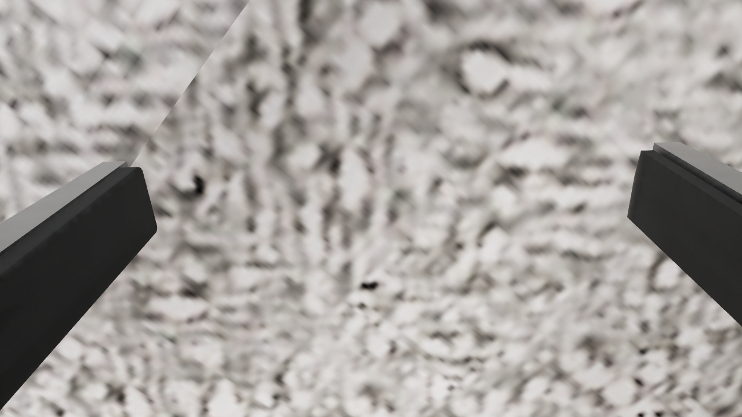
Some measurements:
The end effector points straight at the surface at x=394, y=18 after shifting 0.004 m to the right and 0.020 m up.
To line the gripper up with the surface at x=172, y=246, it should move 0.091 m to the left and 0.073 m down.
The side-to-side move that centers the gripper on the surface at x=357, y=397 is 0.010 m to the left.
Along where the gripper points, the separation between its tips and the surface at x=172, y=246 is 0.106 m.
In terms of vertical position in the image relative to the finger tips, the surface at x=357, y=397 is further down.
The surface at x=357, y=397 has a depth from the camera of 0.238 m.
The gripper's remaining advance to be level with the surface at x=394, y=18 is 0.112 m.
